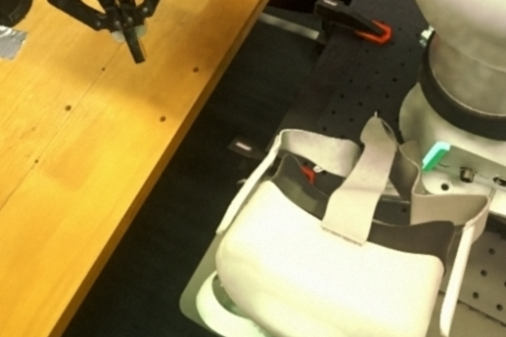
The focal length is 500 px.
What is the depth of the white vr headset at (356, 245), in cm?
38.6
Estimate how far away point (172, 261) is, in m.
1.409
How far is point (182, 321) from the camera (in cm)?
133.7
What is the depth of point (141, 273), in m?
1.402
